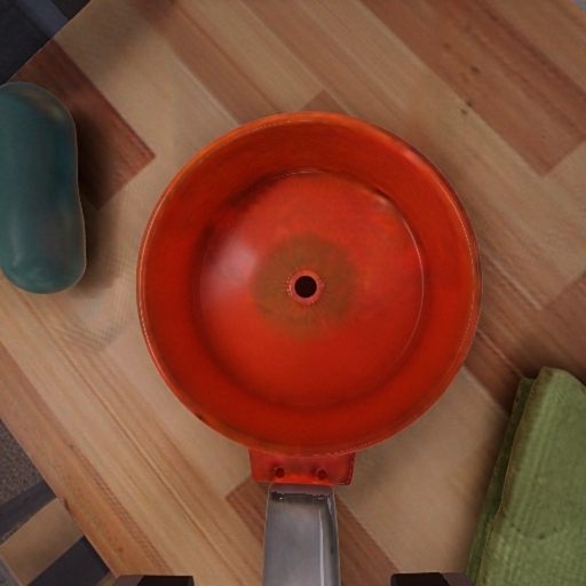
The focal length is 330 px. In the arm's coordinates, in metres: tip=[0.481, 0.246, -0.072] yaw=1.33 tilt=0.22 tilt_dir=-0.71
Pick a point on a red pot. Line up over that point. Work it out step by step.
Red pot: pixel (261, 308)
Where the gripper would land: (296, 573)
Error right in the image: about -0.014 m
Error up in the image: about 0.064 m
Image right, in the arm's axes = (cos(yaw), sin(yaw)) = (cos(1.33), sin(1.33)) = (0.238, 0.971)
Image up, in the arm's axes = (-sin(yaw), cos(yaw)) = (-0.971, 0.238)
Move = error right * image right + error up * image up = -0.014 * (0.238, 0.971) + 0.064 * (-0.971, 0.238) = (-0.065, 0.002) m
Target = tip + move = (0.481, 0.246) + (-0.065, 0.002) = (0.416, 0.248) m
Distance to move = sqrt((-0.065)^2 + 0.002^2) = 0.065 m
Lined up to begin with (within 0.02 m)? 0.065 >= 0.02, so no
